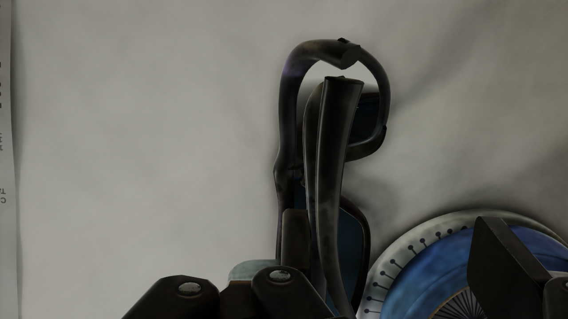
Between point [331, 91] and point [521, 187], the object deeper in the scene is point [521, 187].
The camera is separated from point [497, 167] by 23.9 centimetres.
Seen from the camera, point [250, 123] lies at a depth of 23.1 centimetres.
